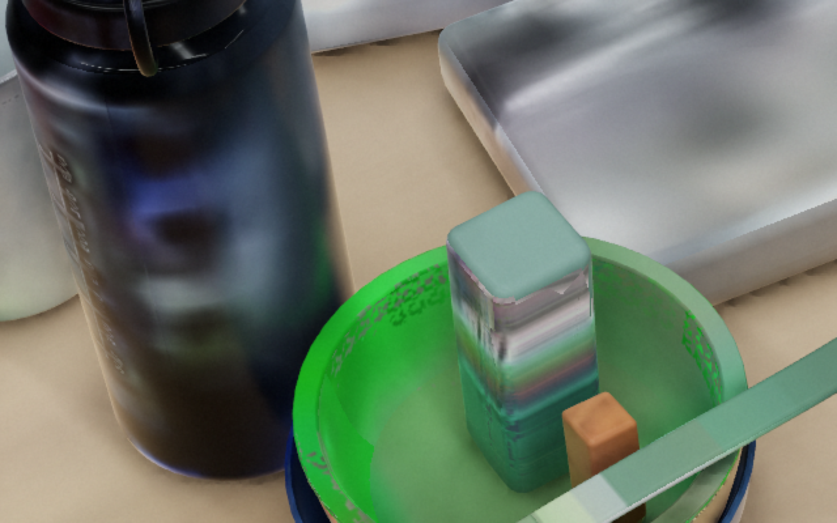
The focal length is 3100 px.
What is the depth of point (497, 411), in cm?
98.3
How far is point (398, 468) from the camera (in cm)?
101.1
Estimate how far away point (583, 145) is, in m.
1.086
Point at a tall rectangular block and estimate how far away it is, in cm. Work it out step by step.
Position in the image: (526, 250)
Edge pixels: (456, 348), (596, 335)
Size in the image = sqrt((596 - 456)^2 + (348 - 335)^2) = 141 px
Physical size: about 4.6 cm
Depth = focal length * physical size / size in the image = 3100 * 4.6 / 141 = 101.1 cm
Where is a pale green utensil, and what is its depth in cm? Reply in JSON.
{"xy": [632, 487], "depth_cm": 93.5}
